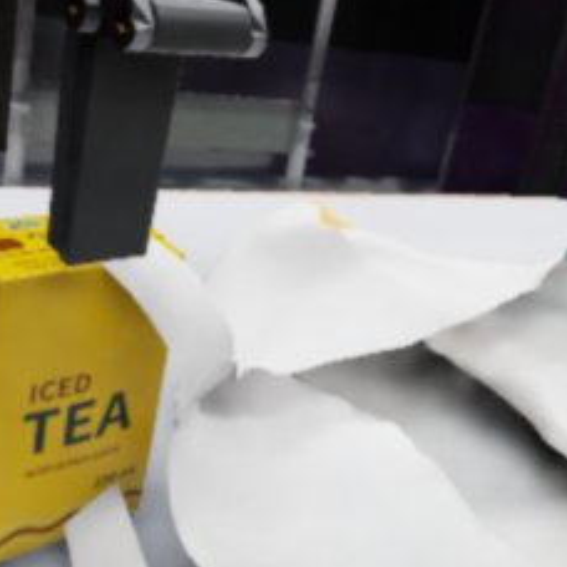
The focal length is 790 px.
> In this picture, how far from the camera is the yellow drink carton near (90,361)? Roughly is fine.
about 25 cm
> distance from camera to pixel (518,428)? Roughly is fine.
about 38 cm
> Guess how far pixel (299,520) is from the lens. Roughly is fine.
about 25 cm
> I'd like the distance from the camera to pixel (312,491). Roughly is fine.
about 26 cm
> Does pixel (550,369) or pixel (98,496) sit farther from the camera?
pixel (550,369)
